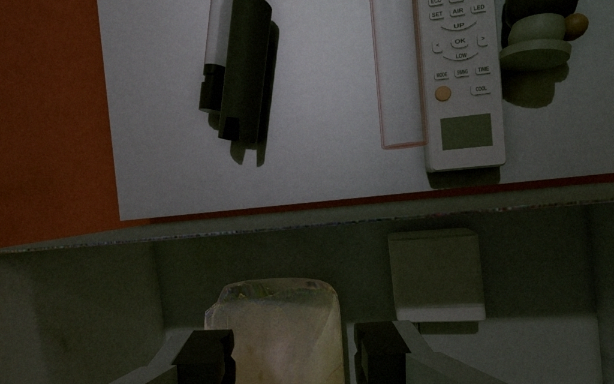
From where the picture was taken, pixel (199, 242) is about 264 millimeters away.
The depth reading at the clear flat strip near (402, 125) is 180 millimeters.
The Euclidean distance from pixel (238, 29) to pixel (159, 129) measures 96 millimeters.
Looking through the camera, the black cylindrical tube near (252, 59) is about 197 millimeters away.
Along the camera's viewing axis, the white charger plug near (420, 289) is 203 millimeters out.
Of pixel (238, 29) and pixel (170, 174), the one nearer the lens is pixel (238, 29).
